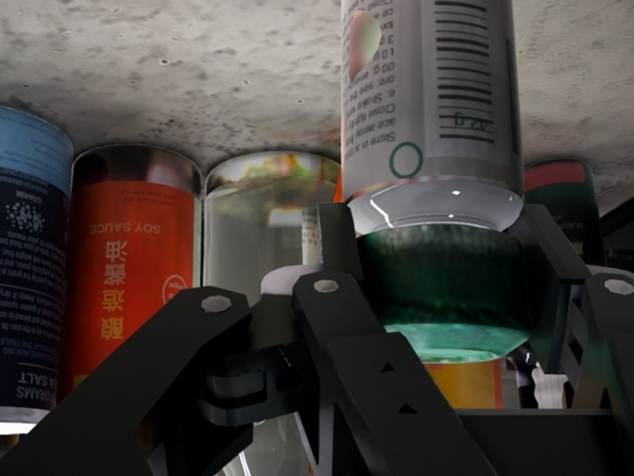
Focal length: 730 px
Input: Camera distance of the spot at (198, 425)? Roughly is fine.
Output: 13cm
Input: Tell me how far into the scene the spot at (4, 111) sits, measured from the camera. Roughly is fine.
Output: 33cm
Input: How do the spot at (173, 167) and the spot at (377, 144) compare, which is closer to the camera?
Output: the spot at (377, 144)
Input: Identify the one closer to the camera: the spot at (424, 239) or the spot at (77, 322).
Output: the spot at (424, 239)
Input: How long would a straight line from the spot at (77, 322) to the spot at (173, 167) be? Roughly is fine.
Output: 9cm
Input: Check whether the distance from the camera to the spot at (528, 268) is below 11cm. Reply YES or NO.
Output: NO
